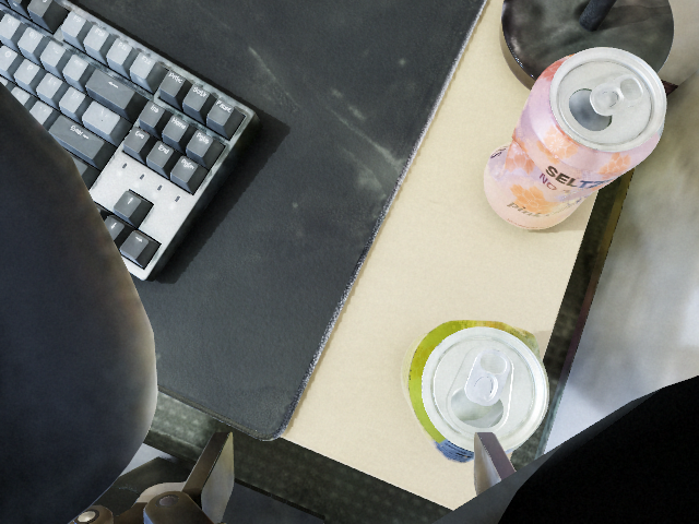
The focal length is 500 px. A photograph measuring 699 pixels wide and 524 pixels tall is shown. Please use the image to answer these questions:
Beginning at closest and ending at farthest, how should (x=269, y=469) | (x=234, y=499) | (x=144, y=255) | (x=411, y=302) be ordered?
(x=144, y=255) < (x=411, y=302) < (x=234, y=499) < (x=269, y=469)

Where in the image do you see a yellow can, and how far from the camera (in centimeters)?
[506,373], 21.8 centimeters

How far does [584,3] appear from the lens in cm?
35.5

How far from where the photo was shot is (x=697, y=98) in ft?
3.17

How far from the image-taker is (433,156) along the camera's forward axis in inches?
14.06

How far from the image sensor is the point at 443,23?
1.217ft

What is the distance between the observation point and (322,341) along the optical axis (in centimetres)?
33.1

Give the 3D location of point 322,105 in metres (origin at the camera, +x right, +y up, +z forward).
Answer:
(-0.019, 0.113, 0.360)

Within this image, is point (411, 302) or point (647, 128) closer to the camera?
point (647, 128)

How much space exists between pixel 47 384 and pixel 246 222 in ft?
1.04

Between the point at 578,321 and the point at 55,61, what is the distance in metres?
1.08

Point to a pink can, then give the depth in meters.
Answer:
[584, 142], 0.232 meters

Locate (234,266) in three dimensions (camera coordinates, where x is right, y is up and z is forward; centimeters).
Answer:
(-7.8, -0.3, 33.9)

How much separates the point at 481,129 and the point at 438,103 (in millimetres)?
36

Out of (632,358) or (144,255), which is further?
(632,358)

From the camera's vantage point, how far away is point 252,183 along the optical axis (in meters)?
0.35

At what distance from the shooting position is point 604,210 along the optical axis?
3.802 feet

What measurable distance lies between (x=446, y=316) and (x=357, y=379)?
7.3 centimetres

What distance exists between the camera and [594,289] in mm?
1085
